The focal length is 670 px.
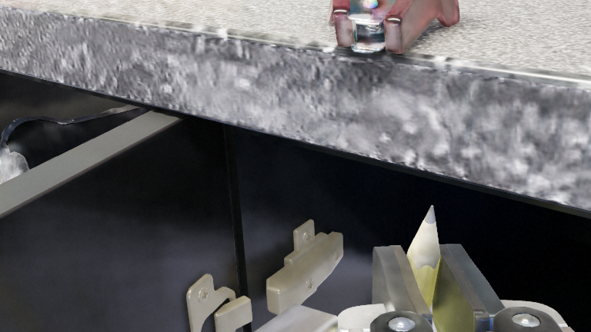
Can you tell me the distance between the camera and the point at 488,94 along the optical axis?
7.12 inches

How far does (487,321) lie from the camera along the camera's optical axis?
0.131 meters

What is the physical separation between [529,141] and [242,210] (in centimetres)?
16.4

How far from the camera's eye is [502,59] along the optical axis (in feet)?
0.599

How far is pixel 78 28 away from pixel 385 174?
0.212m

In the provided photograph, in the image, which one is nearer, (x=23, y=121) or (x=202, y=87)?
(x=202, y=87)

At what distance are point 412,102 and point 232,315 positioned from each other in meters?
0.161

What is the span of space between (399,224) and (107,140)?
0.253 m

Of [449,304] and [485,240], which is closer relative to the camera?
[449,304]

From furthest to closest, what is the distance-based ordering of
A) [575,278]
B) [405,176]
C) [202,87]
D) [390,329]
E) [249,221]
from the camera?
[575,278] → [405,176] → [249,221] → [202,87] → [390,329]

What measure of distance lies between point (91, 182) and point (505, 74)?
0.451 ft

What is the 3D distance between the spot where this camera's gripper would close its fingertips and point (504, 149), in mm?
45

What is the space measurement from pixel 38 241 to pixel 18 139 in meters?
0.444

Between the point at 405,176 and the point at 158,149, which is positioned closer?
the point at 158,149

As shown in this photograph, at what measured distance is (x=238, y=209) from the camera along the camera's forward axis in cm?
31.5

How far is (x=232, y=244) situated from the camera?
1.038 feet

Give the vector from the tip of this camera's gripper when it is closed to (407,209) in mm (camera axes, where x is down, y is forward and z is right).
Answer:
(1, 289, 46)

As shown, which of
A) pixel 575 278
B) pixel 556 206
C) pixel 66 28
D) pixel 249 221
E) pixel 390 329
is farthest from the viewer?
pixel 575 278

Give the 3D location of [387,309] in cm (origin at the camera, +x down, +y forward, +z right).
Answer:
(3.1, 14.4, 2.0)

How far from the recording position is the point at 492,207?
0.596m

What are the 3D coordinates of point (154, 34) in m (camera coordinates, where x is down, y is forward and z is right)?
(-0.050, 0.257, -0.054)

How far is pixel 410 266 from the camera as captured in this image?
0.153 meters

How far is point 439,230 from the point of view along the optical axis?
51.1cm

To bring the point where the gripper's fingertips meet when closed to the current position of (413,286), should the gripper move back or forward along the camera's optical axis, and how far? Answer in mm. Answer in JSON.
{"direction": "back", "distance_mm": 25}

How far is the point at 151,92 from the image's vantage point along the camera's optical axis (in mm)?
270

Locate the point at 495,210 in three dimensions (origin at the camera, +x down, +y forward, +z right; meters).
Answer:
(0.041, 0.605, 0.180)

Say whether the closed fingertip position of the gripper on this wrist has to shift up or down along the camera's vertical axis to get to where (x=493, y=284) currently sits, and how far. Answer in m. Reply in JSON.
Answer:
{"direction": "down", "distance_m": 0.086}
